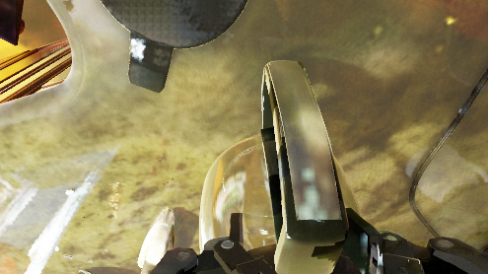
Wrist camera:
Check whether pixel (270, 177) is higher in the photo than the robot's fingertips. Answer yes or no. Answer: Yes
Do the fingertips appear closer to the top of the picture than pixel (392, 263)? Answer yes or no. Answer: Yes
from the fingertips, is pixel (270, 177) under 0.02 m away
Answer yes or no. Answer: No
